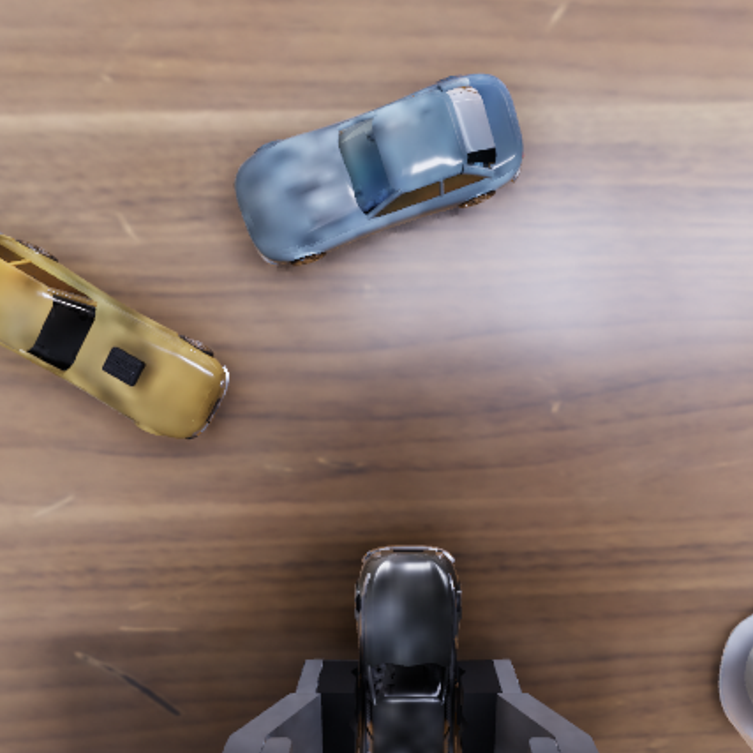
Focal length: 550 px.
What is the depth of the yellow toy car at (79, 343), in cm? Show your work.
Actual span ~ 2.5 cm
Edge pixels: (60, 377), (107, 294)
Span in the image = sqrt((107 - 60)**2 + (377 - 294)**2) = 95 px
Distance from the camera = focal length * actual span / span in the image = 550 * 2.5 / 95 = 14.5 cm
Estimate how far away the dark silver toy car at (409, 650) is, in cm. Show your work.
Actual span ~ 2.6 cm
Edge pixels: (358, 650), (456, 650)
Span in the image = 456 - 358 = 98 px
Distance from the camera = focal length * actual span / span in the image = 550 * 2.6 / 98 = 14.6 cm
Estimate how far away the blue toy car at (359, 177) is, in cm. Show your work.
Actual span ~ 7.2 cm
Edge pixels: (243, 220), (518, 120)
Span in the image = sqrt((518 - 243)**2 + (220 - 120)**2) = 293 px
Distance from the camera = focal length * actual span / span in the image = 550 * 7.2 / 293 = 13.5 cm
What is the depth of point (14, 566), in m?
0.17
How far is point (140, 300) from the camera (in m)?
0.15
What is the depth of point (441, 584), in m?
0.14
